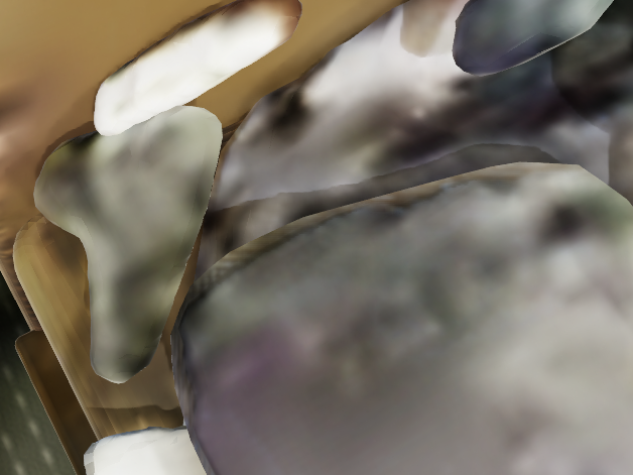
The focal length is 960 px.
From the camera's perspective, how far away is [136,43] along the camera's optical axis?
0.34m

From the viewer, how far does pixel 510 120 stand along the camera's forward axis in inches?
15.63

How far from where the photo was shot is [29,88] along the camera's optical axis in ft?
1.07

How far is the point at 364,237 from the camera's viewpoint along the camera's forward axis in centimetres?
35.0

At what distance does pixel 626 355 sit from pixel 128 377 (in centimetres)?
17.1

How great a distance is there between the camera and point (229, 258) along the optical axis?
0.36 meters

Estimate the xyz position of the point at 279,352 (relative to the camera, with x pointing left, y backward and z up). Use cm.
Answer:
(1.3, -34.1, -4.1)

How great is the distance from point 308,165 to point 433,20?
3.39 inches

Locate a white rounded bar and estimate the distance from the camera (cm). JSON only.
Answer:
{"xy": [140, 89], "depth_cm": 32.9}

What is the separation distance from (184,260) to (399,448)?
0.322 feet

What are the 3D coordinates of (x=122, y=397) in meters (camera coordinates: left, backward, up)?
(0.080, -0.393, -0.066)

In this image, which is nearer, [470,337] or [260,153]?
[470,337]

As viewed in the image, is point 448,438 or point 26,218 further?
point 26,218

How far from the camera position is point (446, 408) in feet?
1.08

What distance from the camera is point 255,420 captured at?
0.34 m

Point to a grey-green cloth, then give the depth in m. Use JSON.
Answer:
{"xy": [120, 218], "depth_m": 0.333}

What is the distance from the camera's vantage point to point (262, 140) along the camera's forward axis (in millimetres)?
419

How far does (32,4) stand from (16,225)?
6.15 inches

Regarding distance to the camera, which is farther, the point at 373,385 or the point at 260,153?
the point at 260,153
